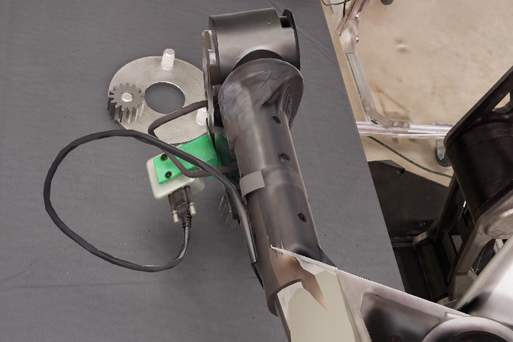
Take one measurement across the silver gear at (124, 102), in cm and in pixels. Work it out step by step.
Actual span ≈ 4.3 cm
Endpoints: (107, 100), (144, 105)
Span in the image = √((144 - 107)² + (105 - 100)²) = 37 px
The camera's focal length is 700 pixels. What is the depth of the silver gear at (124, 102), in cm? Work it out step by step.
Depth = focal length · actual span / span in the image = 700 · 4.3 / 37 = 81.4 cm
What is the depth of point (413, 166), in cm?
209.1
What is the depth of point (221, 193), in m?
0.811
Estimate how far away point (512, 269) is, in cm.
37.7
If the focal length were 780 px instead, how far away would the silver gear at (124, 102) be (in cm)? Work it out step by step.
Depth = focal length · actual span / span in the image = 780 · 4.3 / 37 = 90.6 cm
